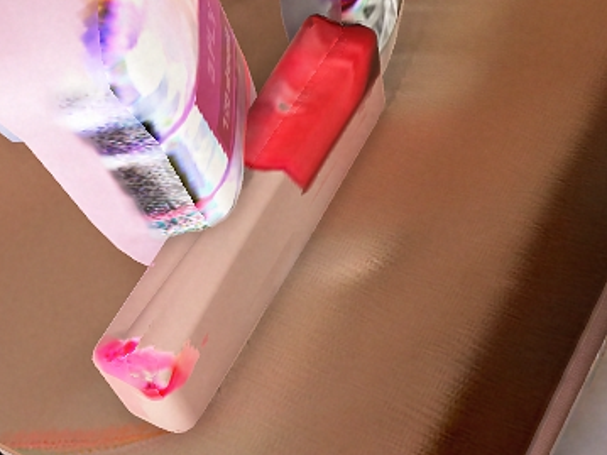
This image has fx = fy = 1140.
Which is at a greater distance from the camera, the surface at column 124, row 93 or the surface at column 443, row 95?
The surface at column 443, row 95.
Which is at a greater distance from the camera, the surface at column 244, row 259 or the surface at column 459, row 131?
The surface at column 459, row 131.
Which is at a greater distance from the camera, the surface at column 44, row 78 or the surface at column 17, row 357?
The surface at column 17, row 357.
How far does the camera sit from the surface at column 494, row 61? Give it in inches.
Approx. 27.2 inches.
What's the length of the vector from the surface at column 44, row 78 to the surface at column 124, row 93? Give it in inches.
Approx. 1.2 inches.
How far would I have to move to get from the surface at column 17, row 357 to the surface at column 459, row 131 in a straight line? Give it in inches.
Approx. 11.0 inches.
